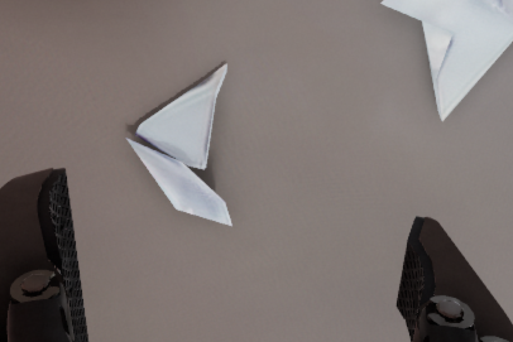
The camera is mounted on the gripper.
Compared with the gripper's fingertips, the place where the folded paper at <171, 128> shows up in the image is higher.
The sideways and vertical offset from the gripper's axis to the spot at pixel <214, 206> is 1 cm to the left and 5 cm down.
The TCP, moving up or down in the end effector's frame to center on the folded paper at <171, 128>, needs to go 2 cm down.
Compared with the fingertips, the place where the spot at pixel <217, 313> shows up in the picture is lower.
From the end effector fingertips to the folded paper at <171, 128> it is 11 cm.
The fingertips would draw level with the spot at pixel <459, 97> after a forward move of 11 cm.
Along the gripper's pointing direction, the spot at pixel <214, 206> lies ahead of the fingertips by 9 cm.
